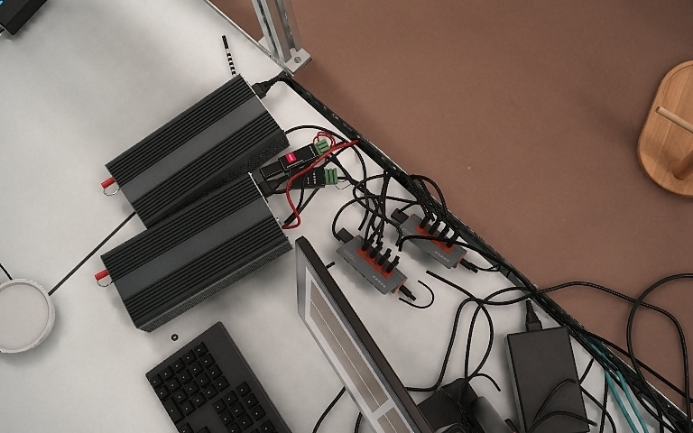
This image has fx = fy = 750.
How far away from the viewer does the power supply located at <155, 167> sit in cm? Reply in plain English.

It's roughly 108.8 cm from the lens.

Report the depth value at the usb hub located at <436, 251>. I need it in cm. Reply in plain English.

I'd say 103.4 cm.

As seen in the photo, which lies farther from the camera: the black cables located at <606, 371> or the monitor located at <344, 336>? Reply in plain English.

The black cables is deeper.

